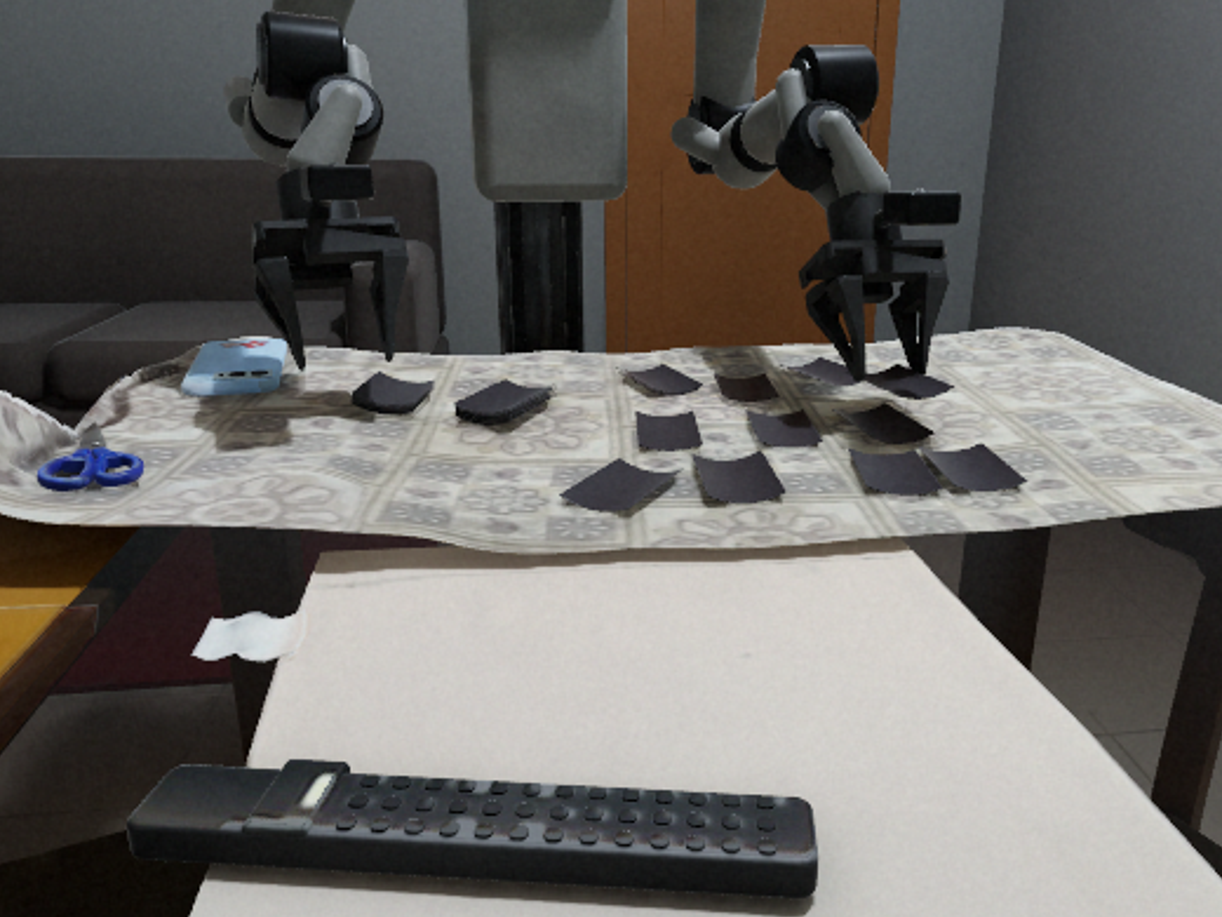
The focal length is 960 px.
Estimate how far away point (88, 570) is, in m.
0.524
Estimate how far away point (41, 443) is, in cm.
60.9
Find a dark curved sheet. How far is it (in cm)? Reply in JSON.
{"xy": [910, 476], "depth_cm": 65.2}
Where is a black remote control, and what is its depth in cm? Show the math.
Location: (229, 831)
Opposite edges: (138, 804), (817, 845)
Apparent span = sqrt((817 - 138)^2 + (845 - 804)^2) = 680 px
Real span ≈ 22.6 cm
Depth = focal length * real span / apparent span = 960 * 22.6 / 680 = 31.9 cm
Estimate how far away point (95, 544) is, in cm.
55.5
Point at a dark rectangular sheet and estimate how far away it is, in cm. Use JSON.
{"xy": [614, 485], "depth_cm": 63.3}
